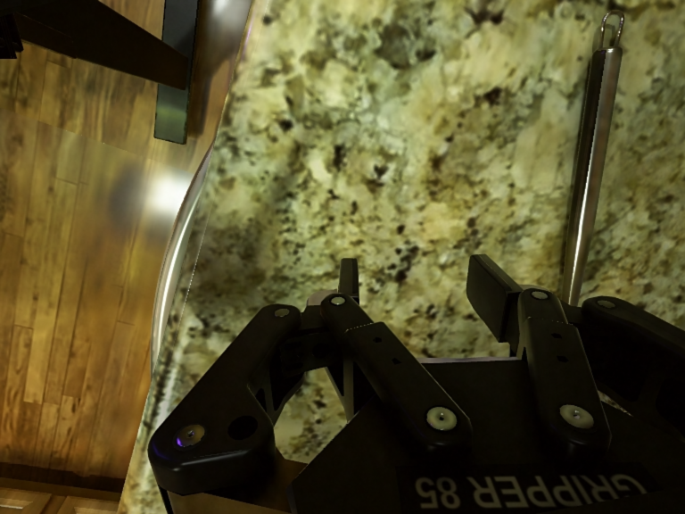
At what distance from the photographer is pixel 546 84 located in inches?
9.18

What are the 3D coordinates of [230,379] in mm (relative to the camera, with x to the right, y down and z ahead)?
(-26, 29, 86)

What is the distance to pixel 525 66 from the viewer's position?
228mm

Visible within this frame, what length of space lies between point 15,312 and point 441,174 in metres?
1.422

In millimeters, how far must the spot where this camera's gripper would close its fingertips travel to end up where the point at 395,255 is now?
93

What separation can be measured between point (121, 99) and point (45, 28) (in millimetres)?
777

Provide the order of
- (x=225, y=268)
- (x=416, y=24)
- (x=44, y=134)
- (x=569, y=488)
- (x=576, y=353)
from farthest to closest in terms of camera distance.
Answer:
(x=44, y=134), (x=225, y=268), (x=416, y=24), (x=576, y=353), (x=569, y=488)

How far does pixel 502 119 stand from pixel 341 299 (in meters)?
0.189

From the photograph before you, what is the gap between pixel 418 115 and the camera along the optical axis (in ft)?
0.753

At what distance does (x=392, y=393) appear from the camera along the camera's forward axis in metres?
0.075

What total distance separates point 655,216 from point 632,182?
0.038 m

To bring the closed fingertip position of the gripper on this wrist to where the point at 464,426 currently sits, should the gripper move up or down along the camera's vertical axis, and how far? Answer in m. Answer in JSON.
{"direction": "down", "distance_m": 0.024}

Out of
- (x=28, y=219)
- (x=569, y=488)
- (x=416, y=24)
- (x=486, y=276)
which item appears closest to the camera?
(x=569, y=488)

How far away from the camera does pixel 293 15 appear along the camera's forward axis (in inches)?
7.97

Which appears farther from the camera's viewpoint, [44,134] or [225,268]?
[44,134]

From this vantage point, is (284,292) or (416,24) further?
(284,292)

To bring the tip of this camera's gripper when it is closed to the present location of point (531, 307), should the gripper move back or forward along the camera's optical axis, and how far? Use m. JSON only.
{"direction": "back", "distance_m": 0.056}

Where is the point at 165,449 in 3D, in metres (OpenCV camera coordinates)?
(-0.034, 0.036, 0.069)

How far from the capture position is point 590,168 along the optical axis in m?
0.239

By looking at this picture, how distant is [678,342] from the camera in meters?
0.094

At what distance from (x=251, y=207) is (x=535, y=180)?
0.196 meters

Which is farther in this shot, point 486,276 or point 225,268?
point 225,268

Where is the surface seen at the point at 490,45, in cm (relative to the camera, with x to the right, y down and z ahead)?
(9.0, -12.9, 22.1)

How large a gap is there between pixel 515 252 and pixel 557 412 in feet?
0.736

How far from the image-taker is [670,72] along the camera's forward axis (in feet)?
0.791

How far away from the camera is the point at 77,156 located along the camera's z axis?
39.68 inches

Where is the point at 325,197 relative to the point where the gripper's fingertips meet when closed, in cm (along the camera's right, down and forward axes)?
(-4.3, -4.6, 7.2)
